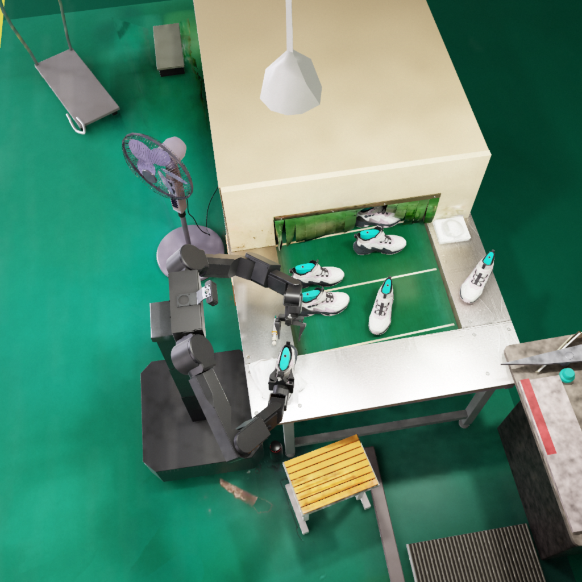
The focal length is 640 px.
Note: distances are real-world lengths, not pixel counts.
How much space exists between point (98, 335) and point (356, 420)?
161.9 cm

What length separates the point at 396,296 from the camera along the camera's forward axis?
10.152ft

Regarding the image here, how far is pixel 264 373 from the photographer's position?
9.327 ft

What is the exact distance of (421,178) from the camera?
2.936m

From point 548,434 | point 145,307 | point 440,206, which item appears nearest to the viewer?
point 548,434

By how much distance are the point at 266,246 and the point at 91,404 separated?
4.592 ft

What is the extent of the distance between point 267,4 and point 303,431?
7.607ft

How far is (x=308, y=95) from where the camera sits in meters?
1.559

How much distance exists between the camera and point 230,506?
335.1cm

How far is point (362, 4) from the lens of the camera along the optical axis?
11.185 ft

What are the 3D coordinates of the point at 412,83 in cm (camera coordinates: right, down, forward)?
(58.9, -100.8, 310.9)

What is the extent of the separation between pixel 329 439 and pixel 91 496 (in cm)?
129.3

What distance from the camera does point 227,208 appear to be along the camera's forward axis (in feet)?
9.513

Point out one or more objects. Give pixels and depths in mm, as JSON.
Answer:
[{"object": "sneaker", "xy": [476, 289], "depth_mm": 2991}, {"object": "yellow stool", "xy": [342, 472], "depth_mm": 2917}, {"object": "white shoe", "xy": [383, 312], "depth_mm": 2968}, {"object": "pedestal fan", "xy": [166, 156], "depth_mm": 3116}]

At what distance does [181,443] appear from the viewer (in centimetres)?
326.9

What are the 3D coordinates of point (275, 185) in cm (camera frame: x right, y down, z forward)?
(-6.6, -46.3, 281.4)

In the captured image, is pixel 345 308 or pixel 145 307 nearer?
pixel 345 308

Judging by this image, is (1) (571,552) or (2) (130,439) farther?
(2) (130,439)
